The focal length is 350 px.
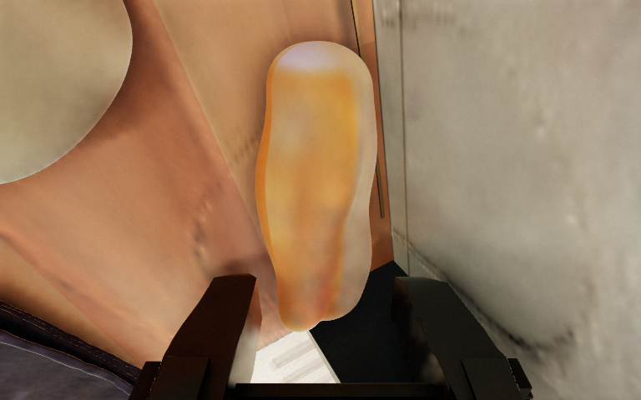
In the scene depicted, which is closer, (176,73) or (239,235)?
(176,73)

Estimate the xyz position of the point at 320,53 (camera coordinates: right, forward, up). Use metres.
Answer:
(0.000, 0.080, 0.034)

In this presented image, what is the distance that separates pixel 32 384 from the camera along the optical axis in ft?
0.348

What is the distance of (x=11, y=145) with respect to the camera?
0.186 feet

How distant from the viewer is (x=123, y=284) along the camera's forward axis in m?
0.112

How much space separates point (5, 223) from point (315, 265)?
82mm

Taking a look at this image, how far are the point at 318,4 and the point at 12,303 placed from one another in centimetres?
12.1

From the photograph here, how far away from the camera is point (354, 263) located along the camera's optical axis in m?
0.114

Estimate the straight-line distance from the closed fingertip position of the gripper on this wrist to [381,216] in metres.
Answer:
0.039

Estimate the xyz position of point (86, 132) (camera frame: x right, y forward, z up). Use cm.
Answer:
(-4.5, 6.7, 1.3)

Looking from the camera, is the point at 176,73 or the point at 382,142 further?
the point at 382,142

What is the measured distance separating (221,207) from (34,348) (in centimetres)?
6.3

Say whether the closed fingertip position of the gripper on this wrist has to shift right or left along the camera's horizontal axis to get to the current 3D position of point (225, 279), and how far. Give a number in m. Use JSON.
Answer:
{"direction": "left", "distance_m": 0.034}

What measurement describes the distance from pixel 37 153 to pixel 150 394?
0.056 meters

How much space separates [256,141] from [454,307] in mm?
78

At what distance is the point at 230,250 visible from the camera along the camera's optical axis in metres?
0.123

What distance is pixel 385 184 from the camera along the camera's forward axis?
5.47 inches

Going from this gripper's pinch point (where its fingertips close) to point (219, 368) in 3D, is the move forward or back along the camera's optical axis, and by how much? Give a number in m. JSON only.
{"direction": "back", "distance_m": 0.038}

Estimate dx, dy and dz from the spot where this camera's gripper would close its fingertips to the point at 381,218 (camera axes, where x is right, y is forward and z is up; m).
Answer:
(0.023, 0.023, 0.023)

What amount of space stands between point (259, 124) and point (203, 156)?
0.063ft

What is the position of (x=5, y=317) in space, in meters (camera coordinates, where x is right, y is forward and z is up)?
(-0.085, 0.094, -0.032)

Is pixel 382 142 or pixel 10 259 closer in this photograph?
pixel 10 259

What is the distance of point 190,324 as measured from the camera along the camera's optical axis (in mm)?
98

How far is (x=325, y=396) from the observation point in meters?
0.088

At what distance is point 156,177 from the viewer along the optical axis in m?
0.099
